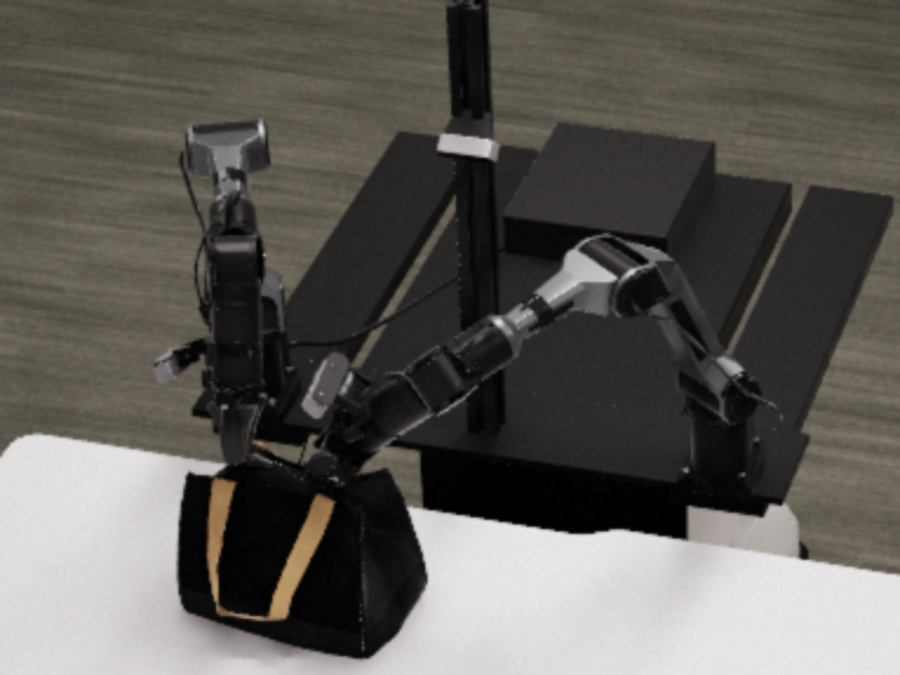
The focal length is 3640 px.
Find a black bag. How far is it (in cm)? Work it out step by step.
Location: (240, 549)
Endpoints: (178, 525), (427, 575)
Apparent size = √((427 - 178)² + (575 - 525)²) = 254 px
True size ≈ 30.0 cm
Depth = focal length · true size / apparent size = 3640 · 30.0 / 254 = 429.9 cm
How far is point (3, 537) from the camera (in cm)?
444.3
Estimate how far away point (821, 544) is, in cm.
564.6
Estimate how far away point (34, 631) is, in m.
4.290
